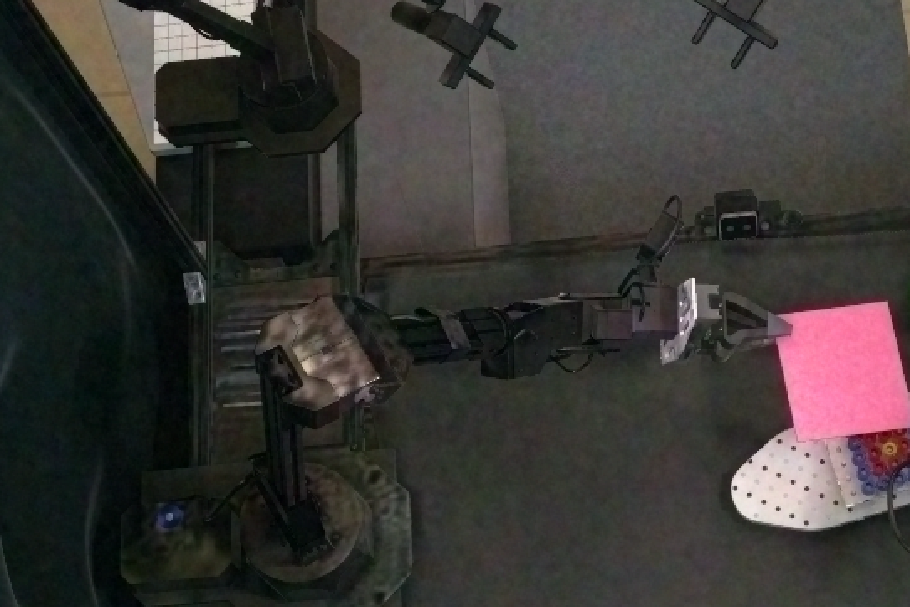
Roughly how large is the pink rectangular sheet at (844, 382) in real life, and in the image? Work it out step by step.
Physical size ≈ 12.9 cm
Opposite edges: (835, 308), (852, 435)
Apparent size = sqrt((852 - 835)^2 + (435 - 308)^2) = 128 px
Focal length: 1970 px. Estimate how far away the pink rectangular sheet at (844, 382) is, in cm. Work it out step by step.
Distance = focal length * physical size / apparent size = 1970 * 12.9 / 128 = 198.5 cm
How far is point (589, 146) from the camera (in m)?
3.048
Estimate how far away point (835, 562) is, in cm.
200.9
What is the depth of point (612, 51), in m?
3.106
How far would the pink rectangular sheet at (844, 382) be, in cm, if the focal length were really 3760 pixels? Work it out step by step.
Distance = focal length * physical size / apparent size = 3760 * 12.9 / 128 = 378.9 cm
